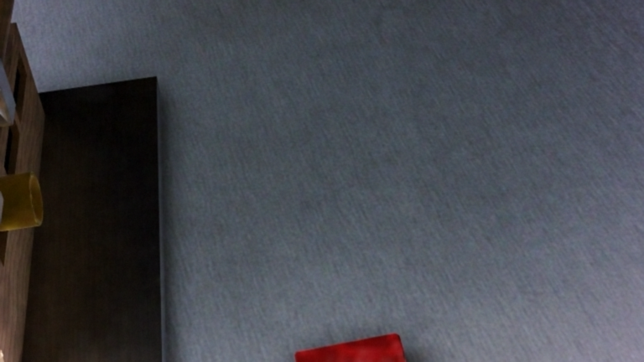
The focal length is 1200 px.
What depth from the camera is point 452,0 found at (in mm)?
614

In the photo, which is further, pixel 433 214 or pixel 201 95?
pixel 201 95

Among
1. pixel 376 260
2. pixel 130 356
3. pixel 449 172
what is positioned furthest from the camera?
pixel 449 172

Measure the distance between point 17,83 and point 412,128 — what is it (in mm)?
175

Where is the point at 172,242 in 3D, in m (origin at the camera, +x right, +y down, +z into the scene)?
(-0.062, 0.026, 0.498)

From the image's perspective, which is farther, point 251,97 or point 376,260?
point 251,97

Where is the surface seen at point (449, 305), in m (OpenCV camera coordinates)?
(0.049, 0.048, 0.458)

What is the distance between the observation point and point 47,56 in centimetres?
60.9

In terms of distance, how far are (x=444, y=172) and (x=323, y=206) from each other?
55 millimetres

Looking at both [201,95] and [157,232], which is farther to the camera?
[201,95]

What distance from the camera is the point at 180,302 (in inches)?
18.58

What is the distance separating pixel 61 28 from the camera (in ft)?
2.056

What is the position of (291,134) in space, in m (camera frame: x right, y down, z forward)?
(-0.014, -0.021, 0.544)

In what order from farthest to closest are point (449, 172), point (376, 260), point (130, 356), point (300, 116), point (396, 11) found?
point (396, 11)
point (300, 116)
point (449, 172)
point (376, 260)
point (130, 356)

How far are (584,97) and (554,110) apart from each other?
0.016 metres

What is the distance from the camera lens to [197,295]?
474 mm

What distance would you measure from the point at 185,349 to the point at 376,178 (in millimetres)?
118

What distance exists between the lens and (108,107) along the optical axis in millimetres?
554

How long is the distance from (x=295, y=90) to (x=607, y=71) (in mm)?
146

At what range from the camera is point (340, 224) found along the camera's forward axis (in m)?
0.497

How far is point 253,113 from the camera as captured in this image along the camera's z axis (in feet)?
1.832

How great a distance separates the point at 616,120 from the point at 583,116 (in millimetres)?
15

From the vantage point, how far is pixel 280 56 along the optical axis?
59.1cm
